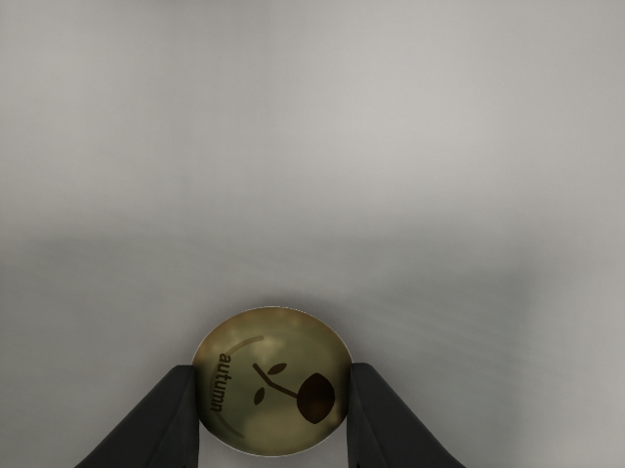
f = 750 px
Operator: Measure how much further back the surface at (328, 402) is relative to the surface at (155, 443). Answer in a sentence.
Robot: I'd say 29 mm.
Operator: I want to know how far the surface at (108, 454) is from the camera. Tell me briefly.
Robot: Somewhere near 80 mm.
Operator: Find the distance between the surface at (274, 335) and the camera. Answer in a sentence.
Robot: It's roughly 108 mm from the lens.
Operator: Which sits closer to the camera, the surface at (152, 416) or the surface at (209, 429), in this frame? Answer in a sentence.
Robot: It looks like the surface at (152, 416) is nearer.
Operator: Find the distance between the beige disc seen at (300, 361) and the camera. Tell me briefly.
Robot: About 109 mm from the camera.
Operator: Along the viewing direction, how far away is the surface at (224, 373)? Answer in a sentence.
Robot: The surface at (224, 373) sits about 109 mm away.
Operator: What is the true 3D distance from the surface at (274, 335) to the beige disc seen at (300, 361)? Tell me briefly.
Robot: Approximately 5 mm.
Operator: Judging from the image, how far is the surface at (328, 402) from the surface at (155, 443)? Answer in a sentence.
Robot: My estimate is 35 mm.
